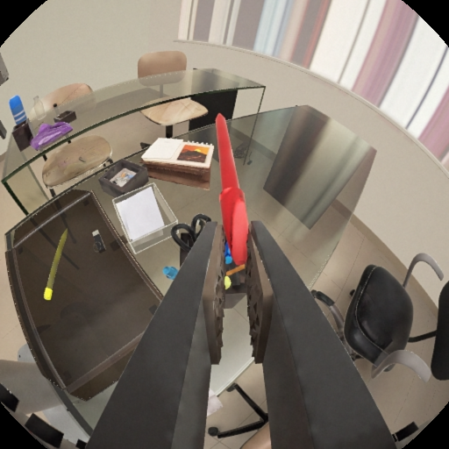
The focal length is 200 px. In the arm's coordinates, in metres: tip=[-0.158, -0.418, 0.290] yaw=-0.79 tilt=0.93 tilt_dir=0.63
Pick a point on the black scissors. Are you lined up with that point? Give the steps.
Black scissors: pixel (190, 229)
Spot straight below the gripper: (203, 320)
Error right in the picture: about -0.026 m
Error up in the picture: about 0.090 m
Picture right, in the arm's axes = (cos(yaw), sin(yaw)) = (cos(-0.79), sin(-0.79)) = (0.704, -0.710)
Picture up, in the arm's axes = (-sin(yaw), cos(yaw)) = (0.710, 0.704)
Move = error right * picture right + error up * picture up = -0.026 * (0.704, -0.710) + 0.090 * (0.710, 0.704) = (0.046, 0.082) m
Target = tip + move = (-0.158, -0.418) + (0.046, 0.082) = (-0.112, -0.336) m
Distance to move = sqrt(0.046^2 + 0.082^2) = 0.094 m
Lined up (within 0.02 m)? 0.094 >= 0.02, so no
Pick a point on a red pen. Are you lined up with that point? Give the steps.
Red pen: pixel (223, 139)
Spot straight below the gripper: (203, 320)
Error right in the picture: about -0.007 m, ignoring height (the point only appears right of the landing spot because of the viewpoint)
Error up in the picture: about 0.070 m
Picture right, in the arm's axes = (cos(yaw), sin(yaw)) = (cos(-0.79), sin(-0.79)) = (0.704, -0.710)
Picture up, in the arm's axes = (-sin(yaw), cos(yaw)) = (0.710, 0.704)
Move = error right * picture right + error up * picture up = -0.007 * (0.704, -0.710) + 0.070 * (0.710, 0.704) = (0.045, 0.054) m
Target = tip + move = (-0.158, -0.418) + (0.045, 0.054) = (-0.113, -0.364) m
Distance to move = sqrt(0.045^2 + 0.054^2) = 0.070 m
Lined up (within 0.02 m)? 0.070 >= 0.02, so no
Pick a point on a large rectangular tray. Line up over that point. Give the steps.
Large rectangular tray: pixel (118, 290)
Spot straight below the gripper: (203, 320)
Error right in the picture: about -0.140 m
Error up in the picture: about 0.032 m
Picture right, in the arm's axes = (cos(yaw), sin(yaw)) = (cos(-0.79), sin(-0.79)) = (0.704, -0.710)
Picture up, in the arm's axes = (-sin(yaw), cos(yaw)) = (0.710, 0.704)
Move = error right * picture right + error up * picture up = -0.140 * (0.704, -0.710) + 0.032 * (0.710, 0.704) = (-0.076, 0.122) m
Target = tip + move = (-0.158, -0.418) + (-0.076, 0.122) = (-0.234, -0.296) m
Distance to move = sqrt((-0.076)^2 + 0.122^2) = 0.144 m
Lined up already (within 0.02 m)? 0.144 >= 0.02, so no
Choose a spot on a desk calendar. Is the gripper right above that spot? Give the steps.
Desk calendar: pixel (162, 160)
Spot straight below the gripper: (203, 320)
Error right in the picture: about -0.110 m
Error up in the picture: about 0.299 m
Picture right, in the arm's axes = (cos(yaw), sin(yaw)) = (cos(-0.79), sin(-0.79)) = (0.704, -0.710)
Picture up, in the arm's axes = (-sin(yaw), cos(yaw)) = (0.710, 0.704)
Move = error right * picture right + error up * picture up = -0.110 * (0.704, -0.710) + 0.299 * (0.710, 0.704) = (0.135, 0.289) m
Target = tip + move = (-0.158, -0.418) + (0.135, 0.289) = (-0.023, -0.129) m
Distance to move = sqrt(0.135^2 + 0.289^2) = 0.319 m
Lined up (within 0.02 m)? 0.319 >= 0.02, so no
